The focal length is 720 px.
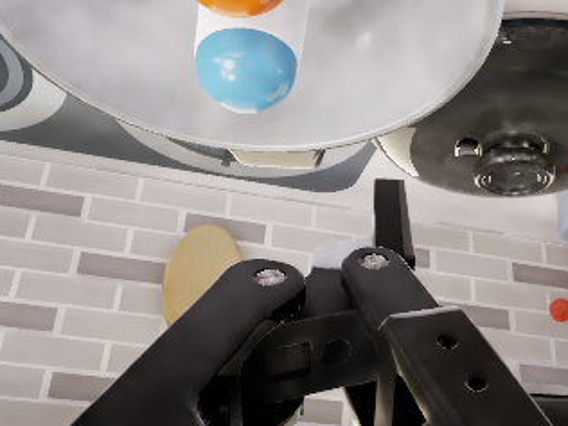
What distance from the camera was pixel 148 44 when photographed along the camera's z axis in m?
0.23

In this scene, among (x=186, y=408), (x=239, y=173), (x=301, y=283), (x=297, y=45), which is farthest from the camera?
(x=239, y=173)

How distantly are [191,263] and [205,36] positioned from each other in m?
0.18

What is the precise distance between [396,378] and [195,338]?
28mm

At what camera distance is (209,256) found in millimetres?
359

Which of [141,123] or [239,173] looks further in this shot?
[239,173]

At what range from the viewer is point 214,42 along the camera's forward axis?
0.19 meters

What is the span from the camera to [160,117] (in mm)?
219

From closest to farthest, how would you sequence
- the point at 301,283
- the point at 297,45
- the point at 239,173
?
the point at 301,283 < the point at 297,45 < the point at 239,173

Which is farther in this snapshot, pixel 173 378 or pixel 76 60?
pixel 76 60

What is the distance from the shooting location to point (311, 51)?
234 mm

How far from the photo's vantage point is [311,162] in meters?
0.24

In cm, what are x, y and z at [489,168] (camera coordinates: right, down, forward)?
(7.8, -1.7, 26.8)

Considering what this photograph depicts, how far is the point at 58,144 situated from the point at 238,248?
99 millimetres

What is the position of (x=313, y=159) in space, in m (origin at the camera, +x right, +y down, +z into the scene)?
(0.010, -0.018, 0.235)

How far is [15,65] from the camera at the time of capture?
30.0 cm

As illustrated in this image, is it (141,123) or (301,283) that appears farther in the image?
(141,123)

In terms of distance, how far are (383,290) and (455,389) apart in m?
0.03

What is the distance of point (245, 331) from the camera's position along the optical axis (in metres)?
0.10

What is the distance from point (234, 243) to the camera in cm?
36.5

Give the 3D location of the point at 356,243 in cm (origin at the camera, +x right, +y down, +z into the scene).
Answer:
(1.4, 0.6, 14.1)

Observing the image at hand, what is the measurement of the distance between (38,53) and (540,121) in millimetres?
173

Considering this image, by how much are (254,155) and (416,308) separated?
0.14 m
